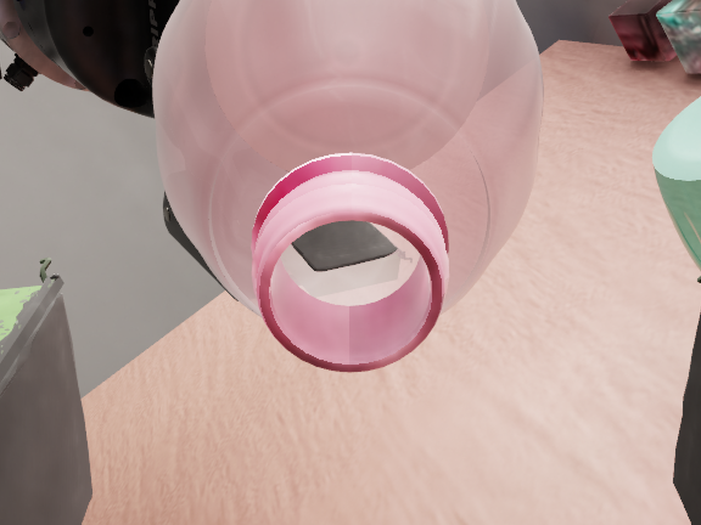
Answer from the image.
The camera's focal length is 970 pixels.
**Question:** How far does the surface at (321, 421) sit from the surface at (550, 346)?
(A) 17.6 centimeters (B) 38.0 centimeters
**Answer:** (A) 17.6 centimeters

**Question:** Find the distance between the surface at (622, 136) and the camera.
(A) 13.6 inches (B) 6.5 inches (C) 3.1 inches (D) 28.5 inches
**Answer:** (D) 28.5 inches

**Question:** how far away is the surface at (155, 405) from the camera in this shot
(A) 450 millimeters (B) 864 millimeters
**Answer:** (B) 864 millimeters

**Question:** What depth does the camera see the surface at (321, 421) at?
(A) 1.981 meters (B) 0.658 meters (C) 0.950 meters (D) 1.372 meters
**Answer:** (B) 0.658 meters

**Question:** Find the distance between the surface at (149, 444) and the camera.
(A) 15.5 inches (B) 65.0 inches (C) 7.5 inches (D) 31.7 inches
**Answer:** (D) 31.7 inches

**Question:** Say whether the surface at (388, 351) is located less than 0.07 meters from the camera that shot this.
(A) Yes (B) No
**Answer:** (B) No

